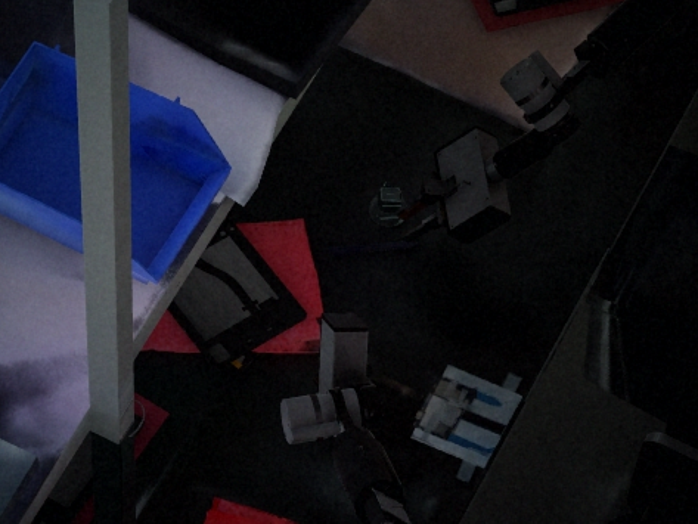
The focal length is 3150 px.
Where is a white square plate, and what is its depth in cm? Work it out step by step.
Pixel: (449, 406)
Opposite edges: (424, 398), (502, 432)
Size in the image = √((502 - 424)² + (432 - 398)²) = 85 px
True size ≈ 12.0 cm
Depth = focal length × true size / size in the image = 3150 × 12.0 / 85 = 444.7 cm
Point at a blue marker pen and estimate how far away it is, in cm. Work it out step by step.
Pixel: (337, 253)
Opposite edges: (329, 251), (420, 243)
Size in the image = √((420 - 329)² + (251 - 243)²) = 91 px
True size ≈ 13.3 cm
Depth = focal length × true size / size in the image = 3150 × 13.3 / 91 = 460.4 cm
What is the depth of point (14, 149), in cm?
402.7
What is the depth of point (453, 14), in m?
4.743
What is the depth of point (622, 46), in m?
4.330
